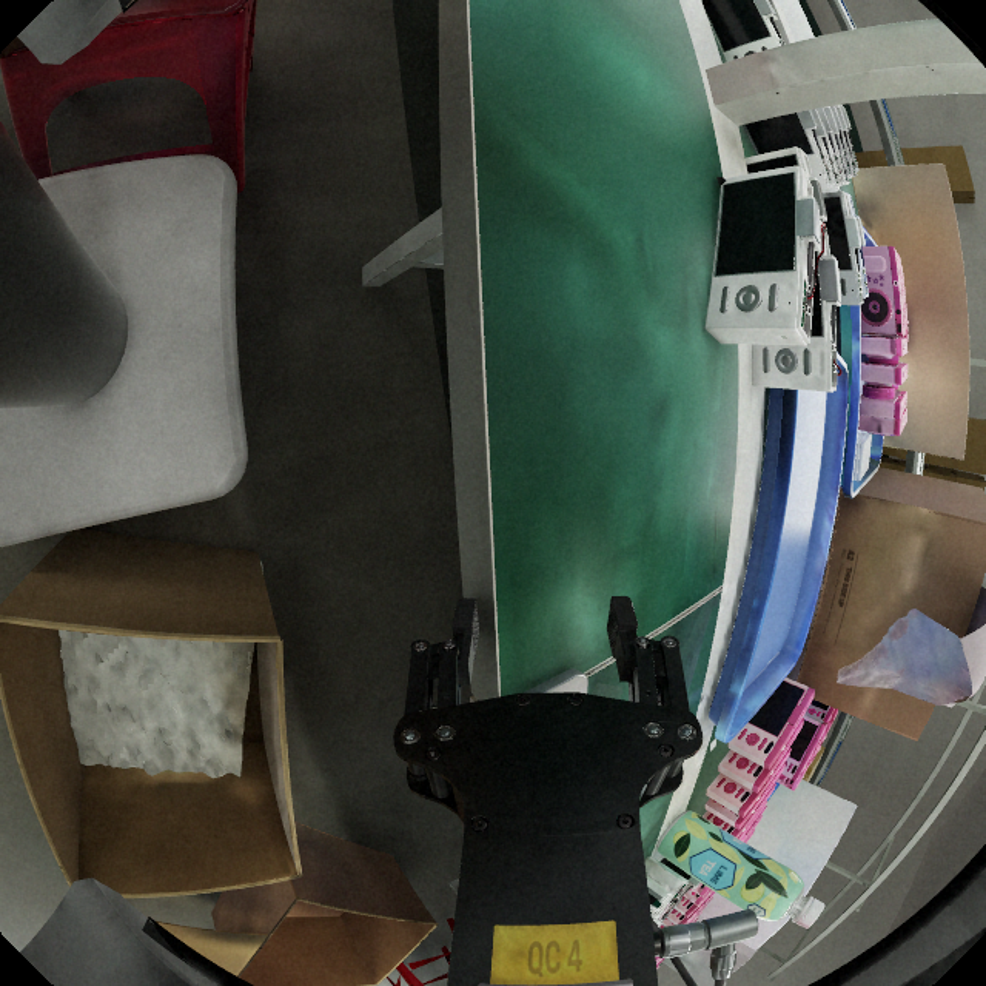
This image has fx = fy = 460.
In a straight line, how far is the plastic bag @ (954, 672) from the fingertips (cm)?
Looks like 43.8cm.

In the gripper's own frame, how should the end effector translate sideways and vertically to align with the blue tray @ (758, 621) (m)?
Shift 0.177m to the right and 0.093m down.

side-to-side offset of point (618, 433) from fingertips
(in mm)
Best guess: 34mm to the right.

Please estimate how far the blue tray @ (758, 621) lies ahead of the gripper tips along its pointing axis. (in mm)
Something like 98mm.

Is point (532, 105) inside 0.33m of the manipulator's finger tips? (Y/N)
Y

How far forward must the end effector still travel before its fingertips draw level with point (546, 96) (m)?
Still 0.067m.

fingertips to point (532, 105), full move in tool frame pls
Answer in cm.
Shift 0.8cm to the left, 21.0cm up and 6.0cm forward.

